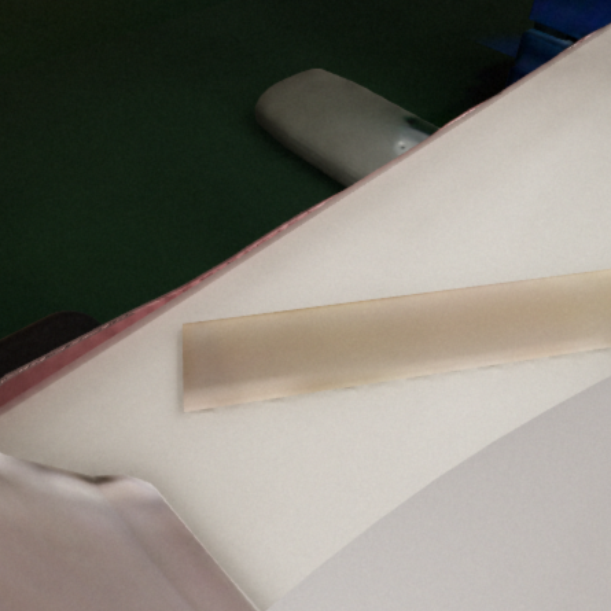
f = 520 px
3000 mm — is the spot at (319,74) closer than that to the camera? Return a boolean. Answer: True
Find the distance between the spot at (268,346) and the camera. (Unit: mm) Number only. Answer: 103
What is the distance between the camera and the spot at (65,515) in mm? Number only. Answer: 54
